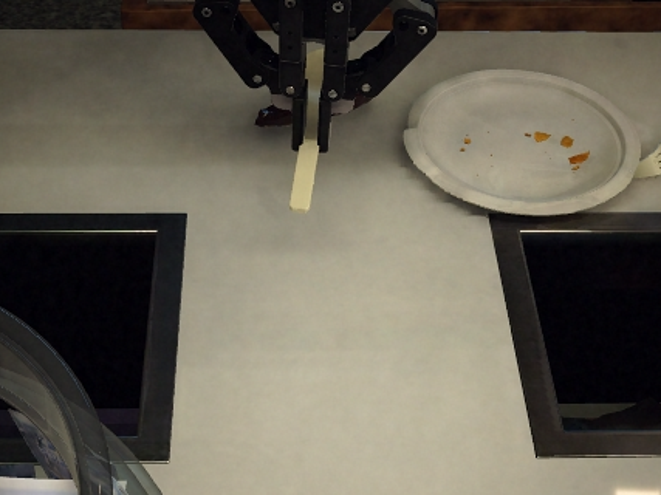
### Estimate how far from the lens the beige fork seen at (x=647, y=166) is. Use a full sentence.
Along the camera's viewing axis, the beige fork seen at (x=647, y=166) is 79 centimeters out.

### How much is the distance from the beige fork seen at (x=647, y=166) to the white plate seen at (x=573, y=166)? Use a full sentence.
The distance separating the beige fork seen at (x=647, y=166) and the white plate seen at (x=573, y=166) is roughly 5 centimeters.

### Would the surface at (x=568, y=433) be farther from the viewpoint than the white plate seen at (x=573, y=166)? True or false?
False

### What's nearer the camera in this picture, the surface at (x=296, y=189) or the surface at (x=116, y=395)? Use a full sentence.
Of the surface at (x=296, y=189) and the surface at (x=116, y=395), the shallower in depth is the surface at (x=296, y=189).

